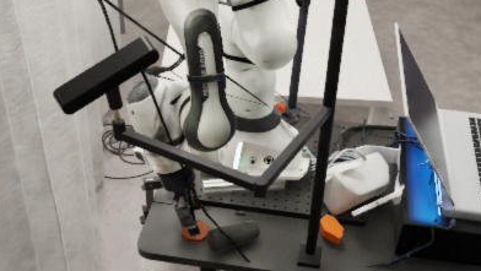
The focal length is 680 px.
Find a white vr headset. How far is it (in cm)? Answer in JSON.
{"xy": [369, 161], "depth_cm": 157.5}
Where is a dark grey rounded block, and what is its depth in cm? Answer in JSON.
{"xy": [246, 236], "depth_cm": 148.2}
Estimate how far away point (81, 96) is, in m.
1.036
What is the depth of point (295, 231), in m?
1.553
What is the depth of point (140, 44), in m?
1.051
